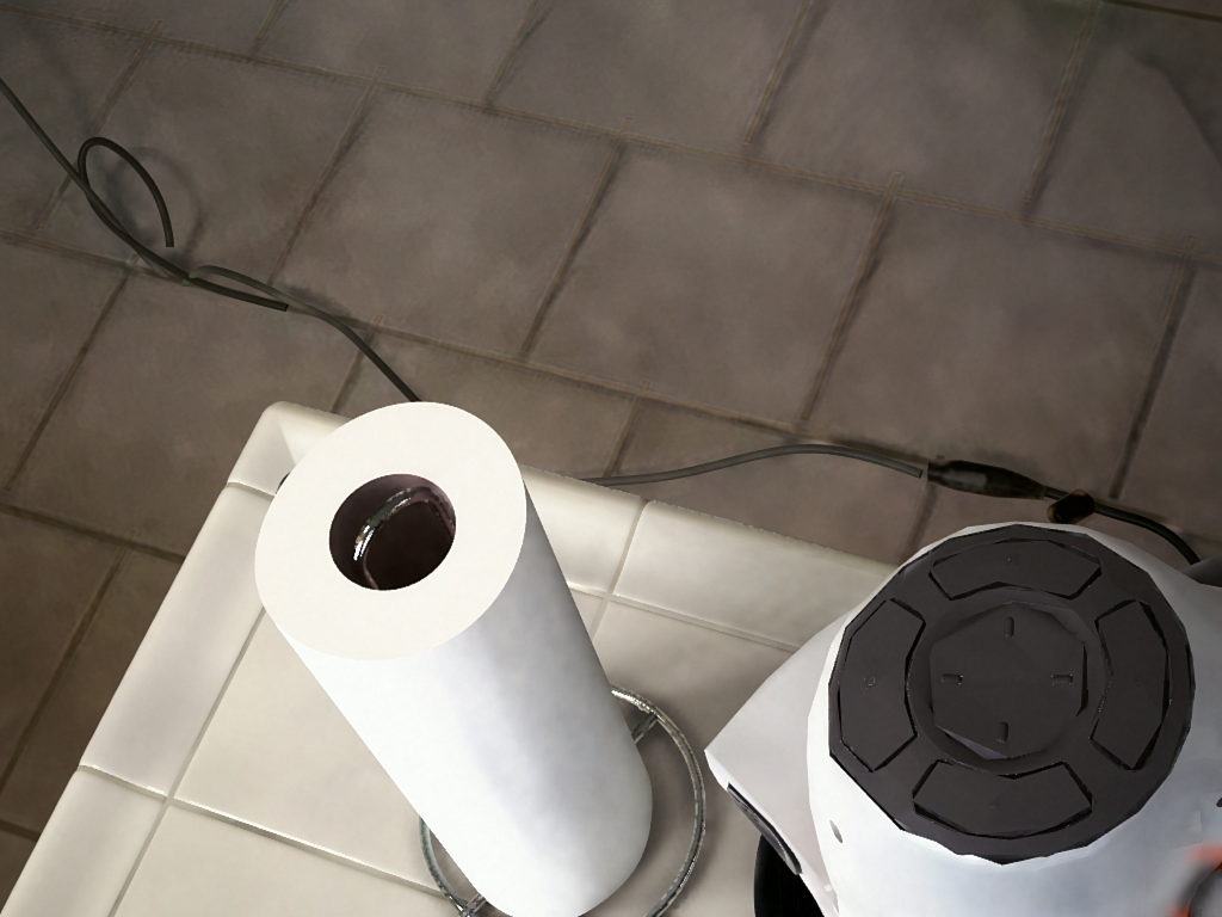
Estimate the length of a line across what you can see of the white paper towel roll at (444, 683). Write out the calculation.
Physical size ≈ 8.8 cm
Edge pixels: (366, 742), (570, 589)
Apparent size = √((570 - 366)² + (742 - 589)²) = 255 px
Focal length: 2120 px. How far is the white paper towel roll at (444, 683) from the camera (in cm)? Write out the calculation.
Distance from the camera = focal length × physical size / apparent size = 2120 × 8.8 / 255 = 73.2 cm
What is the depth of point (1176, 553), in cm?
194.2
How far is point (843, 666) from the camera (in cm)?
42.6
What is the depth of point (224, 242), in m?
2.314
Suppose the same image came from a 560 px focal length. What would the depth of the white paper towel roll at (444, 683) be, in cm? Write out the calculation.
Distance from the camera = focal length × physical size / apparent size = 560 × 8.8 / 255 = 19.3 cm
